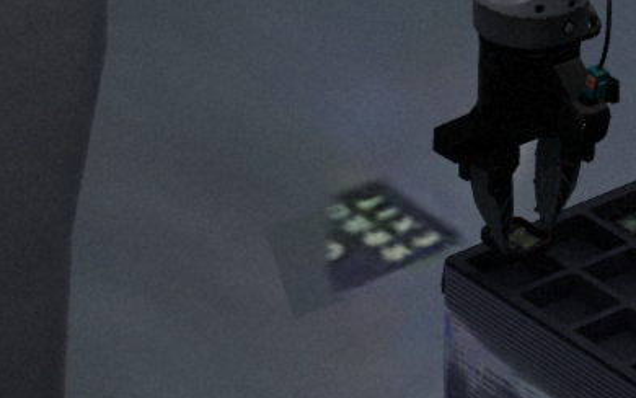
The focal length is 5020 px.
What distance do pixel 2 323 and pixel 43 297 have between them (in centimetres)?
3.4

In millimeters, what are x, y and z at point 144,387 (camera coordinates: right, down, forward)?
(-174, 189, 5049)

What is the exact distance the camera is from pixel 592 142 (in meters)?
3.260

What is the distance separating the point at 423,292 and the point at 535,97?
6.367 feet

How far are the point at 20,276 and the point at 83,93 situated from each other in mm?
129

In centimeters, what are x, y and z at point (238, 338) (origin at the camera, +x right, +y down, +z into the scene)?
(-8.1, 14.2, 513.0)

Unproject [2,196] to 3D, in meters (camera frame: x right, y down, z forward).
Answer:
(-0.201, -0.002, 3.211)

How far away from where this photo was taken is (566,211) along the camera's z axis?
344.0 cm

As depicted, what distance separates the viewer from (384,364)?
5087 millimetres

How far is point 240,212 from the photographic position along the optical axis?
5349mm

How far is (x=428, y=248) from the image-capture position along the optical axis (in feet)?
17.337

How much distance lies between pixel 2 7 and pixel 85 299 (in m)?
2.066

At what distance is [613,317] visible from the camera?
3327mm

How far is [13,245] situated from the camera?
3.237m

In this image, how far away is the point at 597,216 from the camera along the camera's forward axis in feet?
11.316

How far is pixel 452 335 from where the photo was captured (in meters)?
3.401
